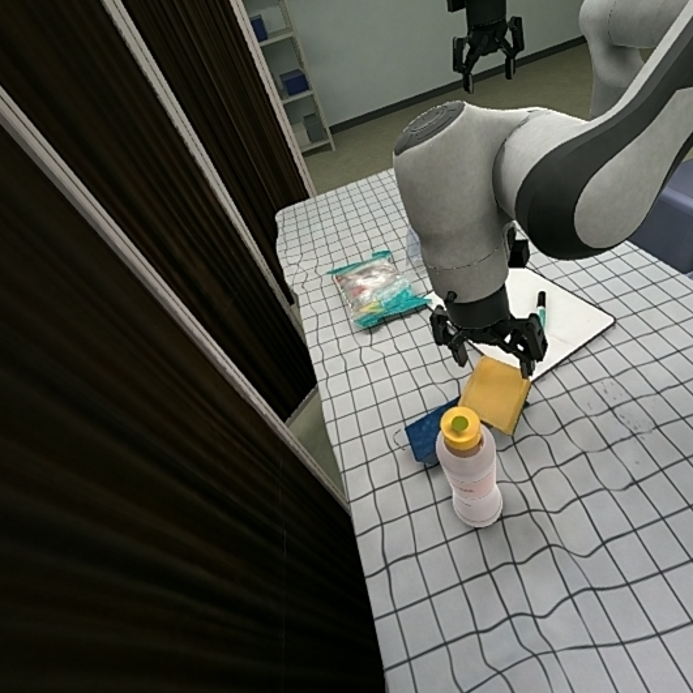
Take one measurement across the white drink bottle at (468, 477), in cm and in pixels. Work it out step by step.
Real span ≈ 5.1 cm
Opposite edges: (449, 481), (495, 472)
Apparent span = √((495 - 449)² + (481 - 472)²) = 47 px
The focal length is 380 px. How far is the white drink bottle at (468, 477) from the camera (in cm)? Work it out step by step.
Depth = focal length · real span / apparent span = 380 · 5.1 / 47 = 41.2 cm
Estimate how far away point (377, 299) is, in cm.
80.8
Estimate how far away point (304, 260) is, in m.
1.040
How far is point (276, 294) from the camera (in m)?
1.257
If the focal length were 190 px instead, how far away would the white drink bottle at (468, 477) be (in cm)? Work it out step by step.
Depth = focal length · real span / apparent span = 190 · 5.1 / 47 = 20.6 cm
